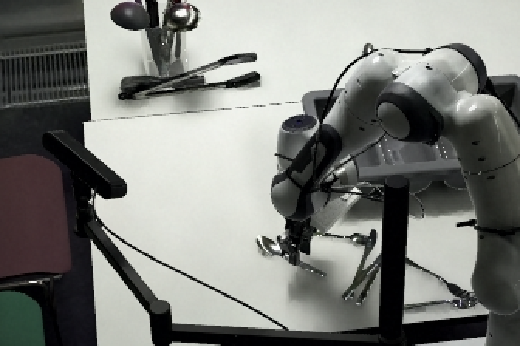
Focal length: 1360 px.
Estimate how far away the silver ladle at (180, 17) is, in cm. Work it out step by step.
Physical size ~ 8.4 cm
Opposite edges: (164, 17), (200, 17)
Size in pixels = 200 - 164 = 36 px
Depth = focal length * physical size / size in pixels = 1360 * 8.4 / 36 = 317.3 cm
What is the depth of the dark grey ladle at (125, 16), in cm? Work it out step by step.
Physical size ~ 8.7 cm
Opposite edges: (110, 16), (148, 16)
Size in pixels = 148 - 110 = 38 px
Depth = focal length * physical size / size in pixels = 1360 * 8.7 / 38 = 311.4 cm
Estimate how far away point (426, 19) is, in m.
3.57
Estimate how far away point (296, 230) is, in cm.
272.8
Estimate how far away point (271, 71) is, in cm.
337.6
